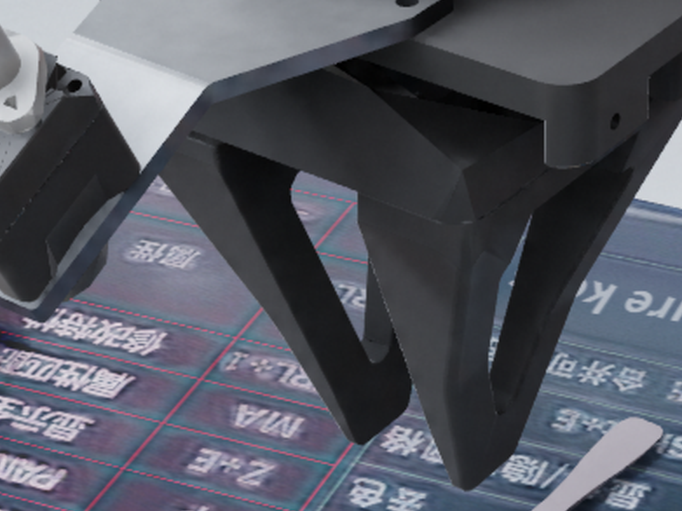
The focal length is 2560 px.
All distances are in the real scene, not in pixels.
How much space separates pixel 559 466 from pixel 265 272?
116mm

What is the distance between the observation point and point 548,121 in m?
0.35

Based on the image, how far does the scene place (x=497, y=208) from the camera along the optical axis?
0.37 m

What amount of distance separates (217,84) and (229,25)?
16 mm

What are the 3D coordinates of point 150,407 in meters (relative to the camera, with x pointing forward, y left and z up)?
(0.530, 0.039, -0.031)

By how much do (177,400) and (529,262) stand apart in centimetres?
12.9

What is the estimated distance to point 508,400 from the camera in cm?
42.9

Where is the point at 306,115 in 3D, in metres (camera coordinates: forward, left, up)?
(0.379, 0.005, 0.021)

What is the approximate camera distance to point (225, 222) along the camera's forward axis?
15.99 inches

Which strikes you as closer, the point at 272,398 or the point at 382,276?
the point at 382,276

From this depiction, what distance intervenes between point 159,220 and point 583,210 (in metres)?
0.19

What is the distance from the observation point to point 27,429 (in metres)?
0.53

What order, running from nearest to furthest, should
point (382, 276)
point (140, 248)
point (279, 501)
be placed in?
1. point (382, 276)
2. point (279, 501)
3. point (140, 248)

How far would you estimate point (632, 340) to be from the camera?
542mm

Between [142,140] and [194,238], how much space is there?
0.808 feet

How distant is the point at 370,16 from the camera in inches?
14.00

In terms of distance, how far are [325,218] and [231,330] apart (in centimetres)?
4.8

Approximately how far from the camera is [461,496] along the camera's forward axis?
1.641 ft

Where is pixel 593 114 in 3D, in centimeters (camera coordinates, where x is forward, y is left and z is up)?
(34.8, -3.4, 1.9)

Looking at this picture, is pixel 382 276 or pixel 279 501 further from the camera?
pixel 279 501

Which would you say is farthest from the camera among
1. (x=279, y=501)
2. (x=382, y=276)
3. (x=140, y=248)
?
(x=140, y=248)

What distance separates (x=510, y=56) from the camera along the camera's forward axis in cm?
35.1
